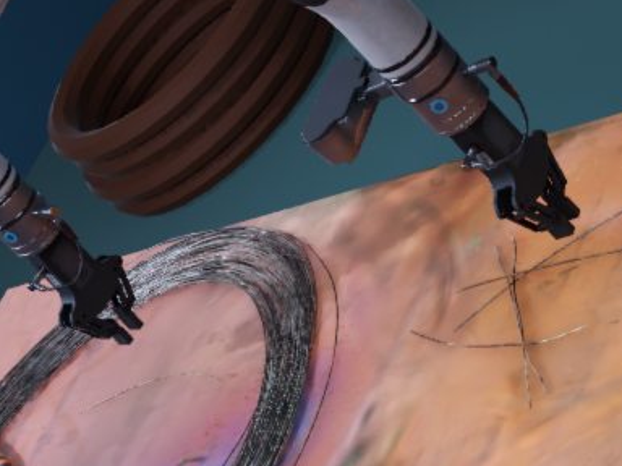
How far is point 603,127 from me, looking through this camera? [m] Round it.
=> I'd say 2.4 m.
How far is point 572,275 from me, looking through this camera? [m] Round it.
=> I'd say 2.3 m.
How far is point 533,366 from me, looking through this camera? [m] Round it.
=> I'd say 2.2 m.
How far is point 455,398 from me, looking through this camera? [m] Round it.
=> I'd say 2.3 m.
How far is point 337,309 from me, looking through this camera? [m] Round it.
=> I'd say 2.6 m.
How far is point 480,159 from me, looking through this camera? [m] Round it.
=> I'd say 2.2 m.
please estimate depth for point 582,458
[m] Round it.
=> 2.1 m, roughly.
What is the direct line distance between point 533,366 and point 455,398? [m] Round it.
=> My estimate is 0.1 m.
